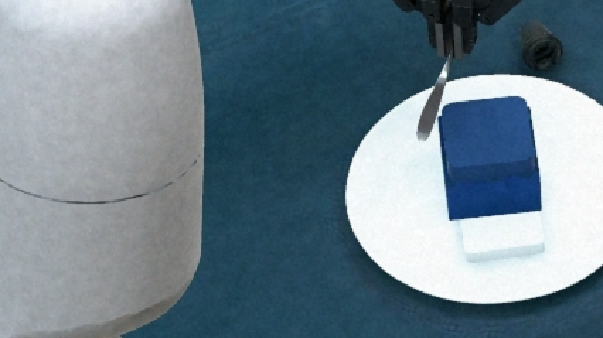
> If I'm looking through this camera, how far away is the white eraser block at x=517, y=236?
6.2 feet
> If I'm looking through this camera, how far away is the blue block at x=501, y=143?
6.2 feet
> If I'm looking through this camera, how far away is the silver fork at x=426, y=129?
6.2 feet
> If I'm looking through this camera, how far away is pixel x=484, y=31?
6.7 feet
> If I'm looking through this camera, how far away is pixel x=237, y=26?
6.8 feet
